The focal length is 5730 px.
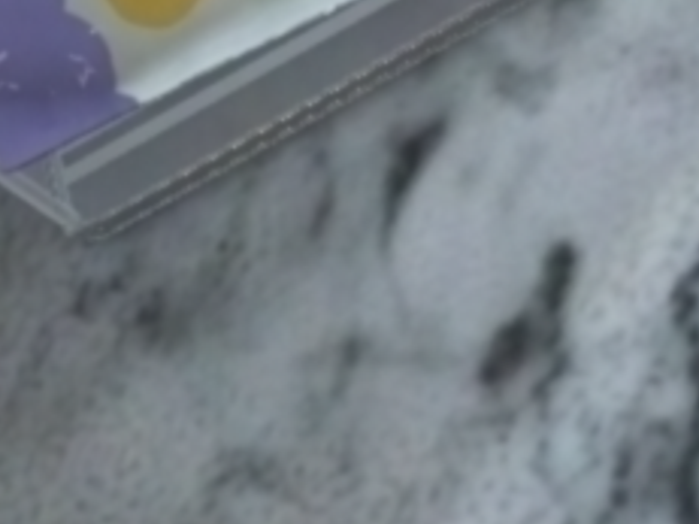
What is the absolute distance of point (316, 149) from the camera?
0.921 meters

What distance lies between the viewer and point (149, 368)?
920 mm

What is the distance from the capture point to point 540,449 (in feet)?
2.852

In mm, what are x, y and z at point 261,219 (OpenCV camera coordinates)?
(-14, -7, 921)

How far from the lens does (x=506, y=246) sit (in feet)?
2.921

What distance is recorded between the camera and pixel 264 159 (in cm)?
92.7

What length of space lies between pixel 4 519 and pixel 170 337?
4.0 cm

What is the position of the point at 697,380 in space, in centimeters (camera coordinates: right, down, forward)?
(5.2, 1.8, 85.8)

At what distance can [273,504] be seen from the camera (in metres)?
0.893

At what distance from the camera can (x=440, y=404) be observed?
2.900 ft

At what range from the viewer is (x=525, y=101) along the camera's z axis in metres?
0.901

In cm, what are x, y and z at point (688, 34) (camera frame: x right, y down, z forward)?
(5.3, -3.5, 88.9)

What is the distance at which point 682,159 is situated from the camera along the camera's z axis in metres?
0.879
